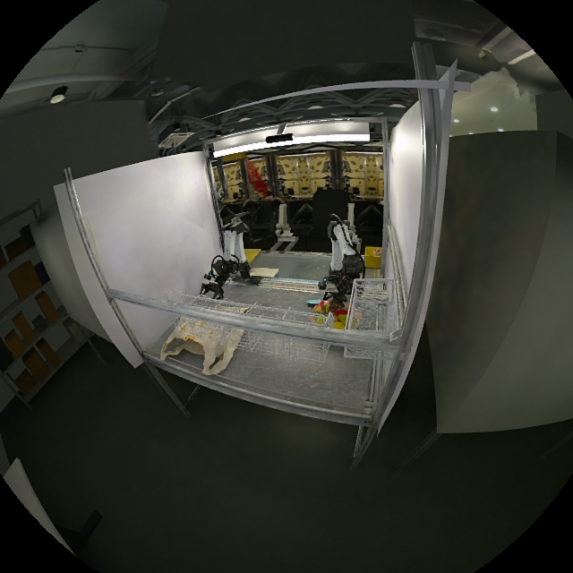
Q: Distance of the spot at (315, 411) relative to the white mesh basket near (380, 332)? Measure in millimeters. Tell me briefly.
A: Straight line: 446 millimetres.
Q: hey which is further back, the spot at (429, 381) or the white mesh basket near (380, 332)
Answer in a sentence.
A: The spot at (429, 381) is further away.
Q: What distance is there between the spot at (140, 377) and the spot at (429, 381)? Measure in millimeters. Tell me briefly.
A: 2543 millimetres
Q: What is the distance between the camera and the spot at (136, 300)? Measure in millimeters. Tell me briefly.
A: About 785 millimetres from the camera.
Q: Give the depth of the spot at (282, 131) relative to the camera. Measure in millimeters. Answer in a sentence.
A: The camera is 1149 millimetres from the spot at (282, 131).
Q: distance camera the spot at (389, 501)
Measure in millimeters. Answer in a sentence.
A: The camera is 850 millimetres from the spot at (389, 501).
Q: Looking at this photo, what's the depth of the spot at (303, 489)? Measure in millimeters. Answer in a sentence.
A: Its depth is about 1017 millimetres.
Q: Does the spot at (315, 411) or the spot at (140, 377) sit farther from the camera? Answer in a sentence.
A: That's the spot at (140, 377).
